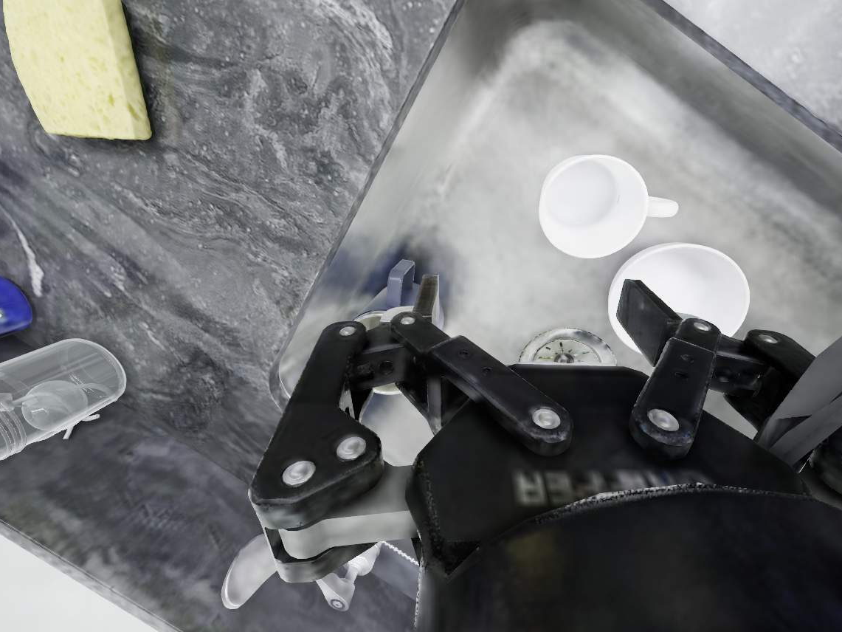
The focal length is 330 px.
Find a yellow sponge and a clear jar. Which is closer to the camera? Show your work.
Yellow sponge: pixel (72, 53), depth ≈ 20.7 cm
Clear jar: pixel (54, 384), depth ≈ 27.3 cm
Depths: 20.7 < 27.3
Closer to the camera: yellow sponge
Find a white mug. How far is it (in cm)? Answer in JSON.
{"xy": [615, 196], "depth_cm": 32.6}
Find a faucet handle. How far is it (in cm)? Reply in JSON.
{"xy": [260, 562], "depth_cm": 23.2}
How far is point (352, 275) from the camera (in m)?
0.340
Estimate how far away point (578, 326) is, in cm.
39.0
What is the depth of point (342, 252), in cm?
27.7
